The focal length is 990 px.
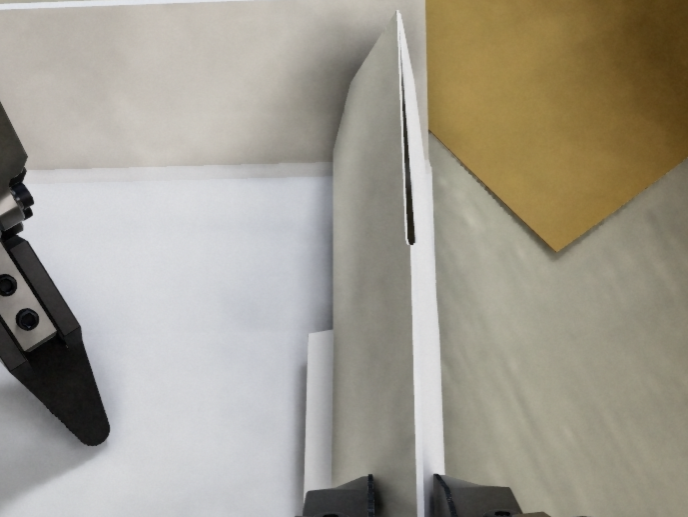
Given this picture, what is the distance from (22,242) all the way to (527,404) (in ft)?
0.451

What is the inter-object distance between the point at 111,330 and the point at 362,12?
0.117 m

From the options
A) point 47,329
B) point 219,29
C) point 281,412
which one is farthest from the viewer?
point 219,29

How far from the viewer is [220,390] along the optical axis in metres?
0.273

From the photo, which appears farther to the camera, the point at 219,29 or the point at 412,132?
the point at 219,29

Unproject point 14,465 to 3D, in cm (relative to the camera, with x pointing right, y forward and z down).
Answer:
(-8.9, 26.7, 5.6)

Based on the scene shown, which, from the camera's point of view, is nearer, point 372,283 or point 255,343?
point 372,283

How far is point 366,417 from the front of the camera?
0.779ft

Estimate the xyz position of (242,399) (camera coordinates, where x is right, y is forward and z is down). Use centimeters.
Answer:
(-2.8, 27.2, 3.9)

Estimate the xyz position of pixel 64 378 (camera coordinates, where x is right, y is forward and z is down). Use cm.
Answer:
(-7.2, 25.4, 3.1)

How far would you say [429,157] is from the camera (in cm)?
30.4

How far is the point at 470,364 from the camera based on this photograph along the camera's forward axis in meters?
0.273

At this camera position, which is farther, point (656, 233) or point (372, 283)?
point (656, 233)

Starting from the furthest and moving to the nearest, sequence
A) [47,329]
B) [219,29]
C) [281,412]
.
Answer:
[219,29] > [281,412] > [47,329]

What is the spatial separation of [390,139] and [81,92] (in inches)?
4.09

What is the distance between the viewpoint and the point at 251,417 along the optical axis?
269 millimetres

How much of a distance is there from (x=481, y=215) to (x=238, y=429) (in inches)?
3.74

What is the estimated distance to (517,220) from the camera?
0.959ft

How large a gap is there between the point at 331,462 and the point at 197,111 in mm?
113

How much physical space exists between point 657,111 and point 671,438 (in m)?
0.104

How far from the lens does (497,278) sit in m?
0.284

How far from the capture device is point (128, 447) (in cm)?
26.7

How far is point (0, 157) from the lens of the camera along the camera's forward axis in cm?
21.9
